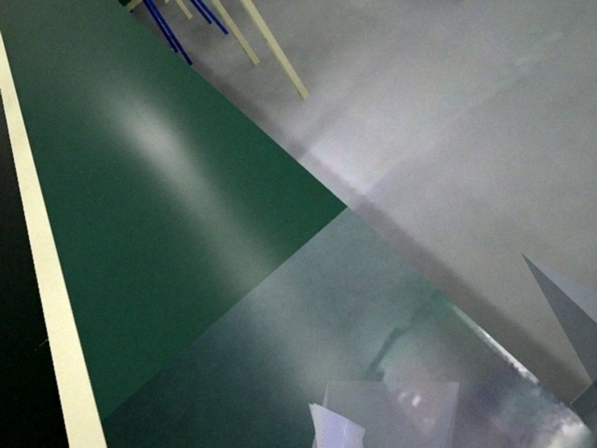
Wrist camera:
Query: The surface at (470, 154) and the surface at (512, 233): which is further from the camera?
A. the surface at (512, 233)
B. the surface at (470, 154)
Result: B
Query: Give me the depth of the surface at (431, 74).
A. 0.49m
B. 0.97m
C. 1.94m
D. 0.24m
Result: C
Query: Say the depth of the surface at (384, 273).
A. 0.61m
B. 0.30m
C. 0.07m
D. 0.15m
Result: A
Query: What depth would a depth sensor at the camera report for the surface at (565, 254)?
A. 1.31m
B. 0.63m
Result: A
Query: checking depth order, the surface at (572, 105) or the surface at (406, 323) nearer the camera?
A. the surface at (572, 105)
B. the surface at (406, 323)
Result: B
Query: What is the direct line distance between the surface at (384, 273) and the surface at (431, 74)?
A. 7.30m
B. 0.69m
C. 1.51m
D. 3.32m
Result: C
